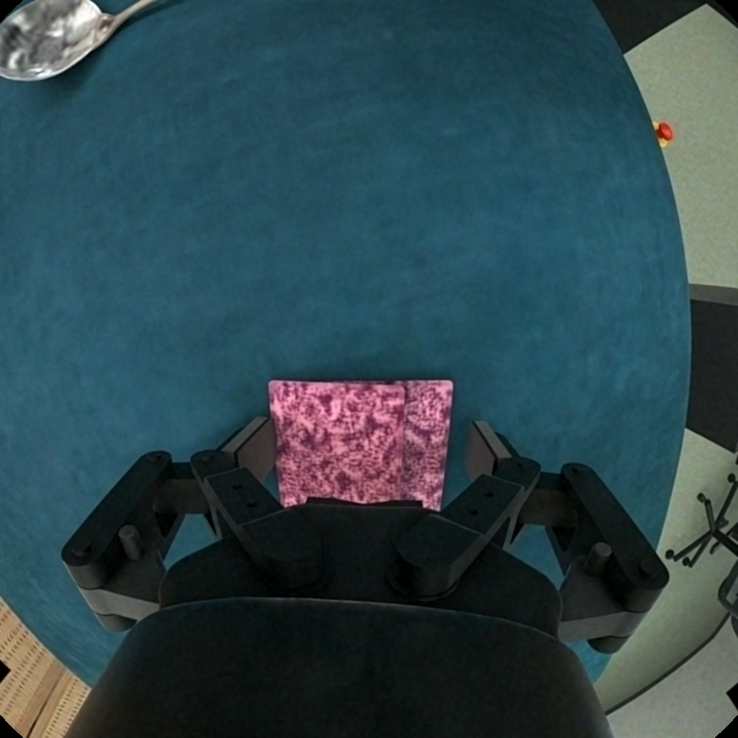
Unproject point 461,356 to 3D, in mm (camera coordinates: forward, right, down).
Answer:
(148, 40, -6)

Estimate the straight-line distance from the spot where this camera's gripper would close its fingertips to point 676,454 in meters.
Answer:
0.23

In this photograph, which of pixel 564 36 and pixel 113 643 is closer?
pixel 564 36

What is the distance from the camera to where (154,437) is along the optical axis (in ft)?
0.48

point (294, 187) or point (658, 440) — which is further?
point (658, 440)

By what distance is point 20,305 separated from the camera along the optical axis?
4.85 inches

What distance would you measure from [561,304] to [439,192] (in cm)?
7.7

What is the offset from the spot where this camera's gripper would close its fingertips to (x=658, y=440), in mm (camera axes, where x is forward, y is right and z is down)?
(18, 191, 18)

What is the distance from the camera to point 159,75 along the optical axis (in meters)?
0.10

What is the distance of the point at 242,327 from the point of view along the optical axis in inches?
5.45

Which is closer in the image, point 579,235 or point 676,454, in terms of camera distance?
point 579,235

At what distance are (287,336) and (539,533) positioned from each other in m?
0.18

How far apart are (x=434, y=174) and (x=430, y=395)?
0.311ft

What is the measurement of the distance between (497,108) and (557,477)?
0.519ft

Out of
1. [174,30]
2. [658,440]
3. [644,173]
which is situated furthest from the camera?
[658,440]

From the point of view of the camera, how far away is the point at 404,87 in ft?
0.39

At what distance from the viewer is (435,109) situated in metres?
0.12

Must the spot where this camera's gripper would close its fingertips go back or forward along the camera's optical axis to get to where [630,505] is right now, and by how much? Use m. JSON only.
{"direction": "forward", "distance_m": 0.029}

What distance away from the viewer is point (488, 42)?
112mm

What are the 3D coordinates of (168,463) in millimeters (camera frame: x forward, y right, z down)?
(97, -65, 30)

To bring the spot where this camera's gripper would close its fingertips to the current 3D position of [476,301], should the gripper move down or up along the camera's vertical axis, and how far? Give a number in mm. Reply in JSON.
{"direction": "up", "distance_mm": 58}

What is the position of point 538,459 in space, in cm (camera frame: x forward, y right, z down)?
(16.5, 9.0, 4.8)

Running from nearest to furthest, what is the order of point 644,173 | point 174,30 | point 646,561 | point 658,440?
point 646,561 < point 174,30 < point 644,173 < point 658,440

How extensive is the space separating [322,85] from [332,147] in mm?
34

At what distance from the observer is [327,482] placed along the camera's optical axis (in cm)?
15.1

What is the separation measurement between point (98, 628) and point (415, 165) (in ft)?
1.38

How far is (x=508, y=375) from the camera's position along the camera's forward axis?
0.499 feet
